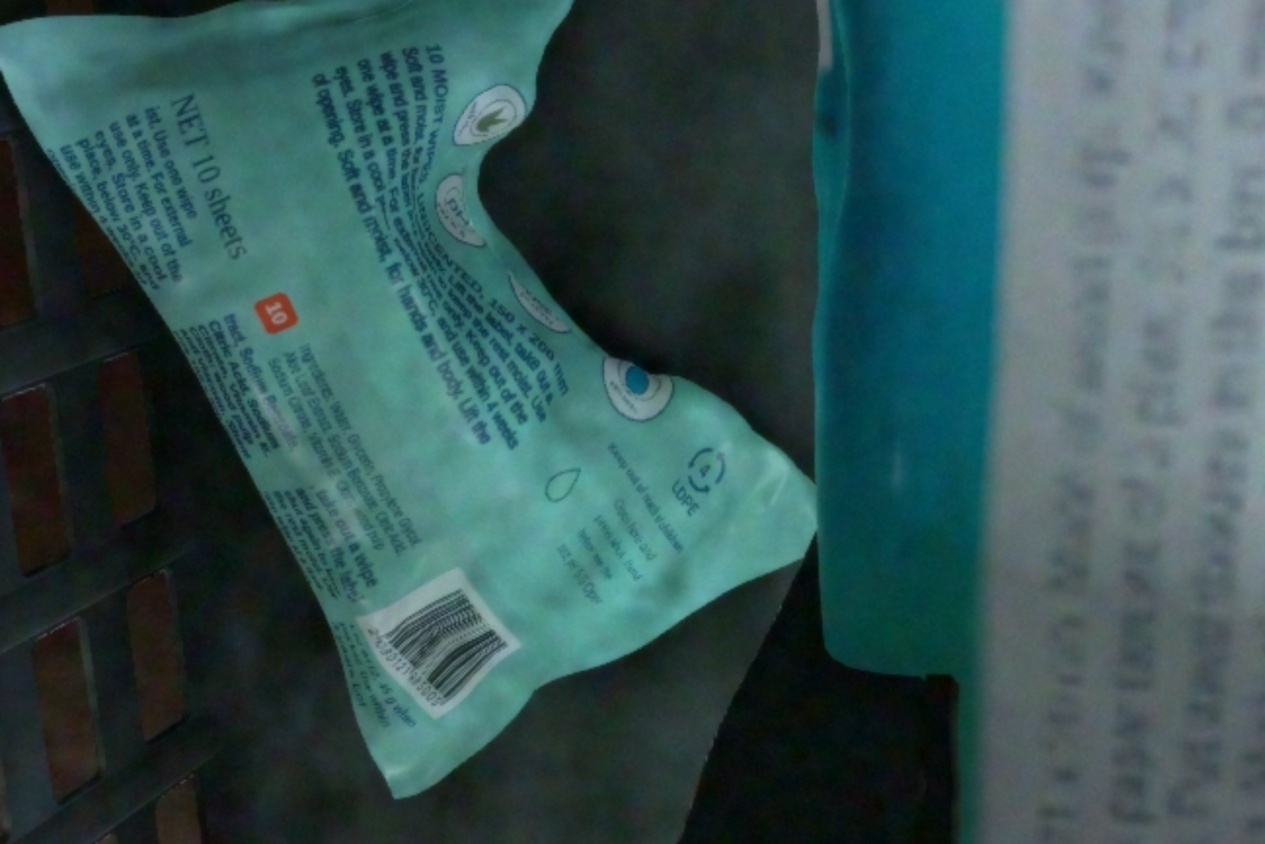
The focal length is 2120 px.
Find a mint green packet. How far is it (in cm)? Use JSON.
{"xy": [535, 498], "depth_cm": 30.5}
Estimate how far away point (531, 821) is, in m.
0.37
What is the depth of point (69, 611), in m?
0.32
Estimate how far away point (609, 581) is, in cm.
32.3
